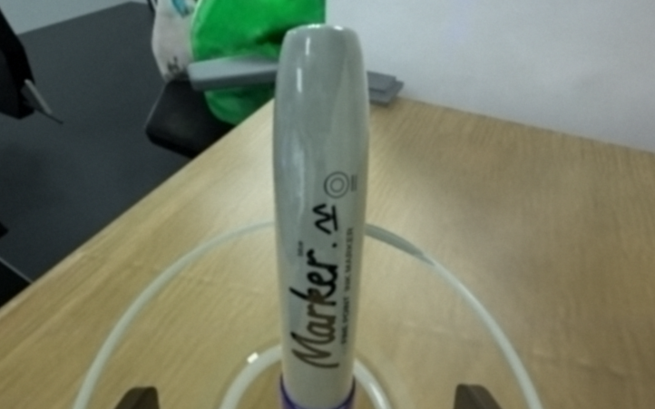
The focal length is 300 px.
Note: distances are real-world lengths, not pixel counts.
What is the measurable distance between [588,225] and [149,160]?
1635mm

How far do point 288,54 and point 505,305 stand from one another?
189mm

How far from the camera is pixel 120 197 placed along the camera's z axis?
125.2cm

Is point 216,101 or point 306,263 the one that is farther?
point 216,101

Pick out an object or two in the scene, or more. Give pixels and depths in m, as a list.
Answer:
- marker [336,219]: 0.058 m

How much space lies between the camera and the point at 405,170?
26.5 cm

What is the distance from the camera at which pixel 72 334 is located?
0.158 metres

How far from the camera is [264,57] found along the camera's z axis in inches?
25.12

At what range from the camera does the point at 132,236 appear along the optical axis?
206mm

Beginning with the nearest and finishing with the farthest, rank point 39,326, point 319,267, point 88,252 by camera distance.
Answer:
point 319,267 < point 39,326 < point 88,252

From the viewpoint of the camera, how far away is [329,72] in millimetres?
51

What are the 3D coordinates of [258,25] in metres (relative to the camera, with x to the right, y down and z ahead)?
(-0.146, -0.364, 0.607)

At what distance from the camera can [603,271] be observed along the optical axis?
202mm

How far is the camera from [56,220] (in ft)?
3.769

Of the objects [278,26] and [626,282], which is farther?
[278,26]

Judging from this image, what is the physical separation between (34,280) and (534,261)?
4.602ft

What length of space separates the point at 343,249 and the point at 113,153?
5.930 ft

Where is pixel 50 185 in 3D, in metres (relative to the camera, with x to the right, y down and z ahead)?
(-1.288, -0.089, 1.289)
